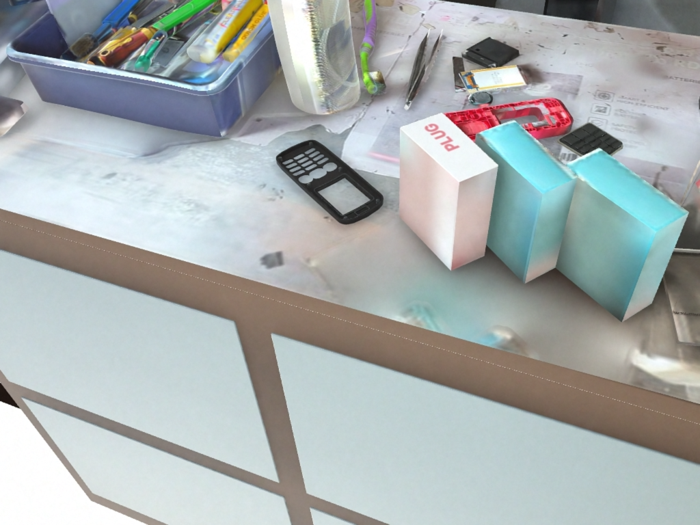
In this photo, does the toothbrush located at <372, 81> lie less than 200 centimeters from the point the shot was taken from? Yes or no?
=> Yes.
Depth comparison between the blue handled brush located at <89, 46> and the clear plastic bottle located at <312, 24>: which is farther?
=> The blue handled brush.
Find the distance between the teal product box located at <621, 247> and the camera. (Unit: cm) Round it.
=> About 45 centimeters.
If I'm looking through this camera, how far away is the screwdriver located at <150, 52> in cm? Round it.
=> About 71 centimeters.
Can you tell me which is farther away, the point at <24, 72> or the point at <341, 314>?
=> The point at <24, 72>.
Tell me the distance from the camera to the point at <336, 473>. (Unit: cm) Round it.
=> About 74 centimeters.
Give me the depth of the point at <632, 415>. (Unit: cm) Round it.
=> About 48 centimeters.
